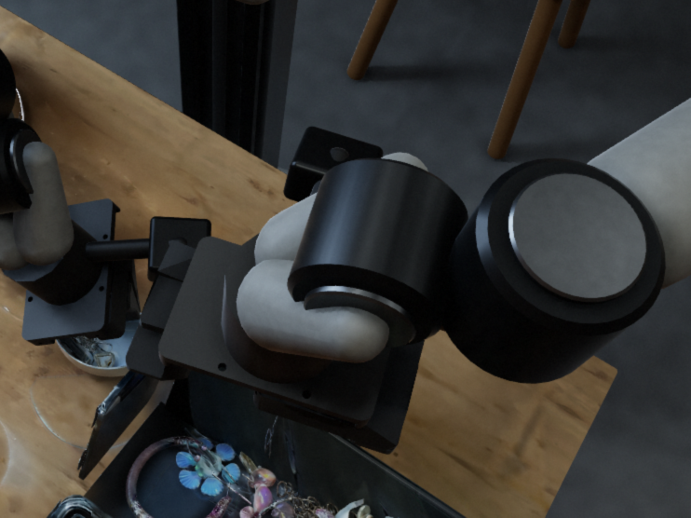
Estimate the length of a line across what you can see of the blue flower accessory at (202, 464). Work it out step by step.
True size ≈ 4.7 cm
Edges: (177, 454), (239, 479)
Size in the image = √((239 - 177)² + (479 - 454)²) = 67 px
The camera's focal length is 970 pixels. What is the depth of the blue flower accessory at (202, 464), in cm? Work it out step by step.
Distance from the camera = focal length × true size / size in the image = 970 × 4.7 / 67 = 68.0 cm
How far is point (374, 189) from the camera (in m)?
0.343
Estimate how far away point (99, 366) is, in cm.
77.3
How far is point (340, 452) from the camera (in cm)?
64.4
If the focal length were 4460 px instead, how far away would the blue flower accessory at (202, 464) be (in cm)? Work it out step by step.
Distance from the camera = focal length × true size / size in the image = 4460 × 4.7 / 67 = 312.9 cm
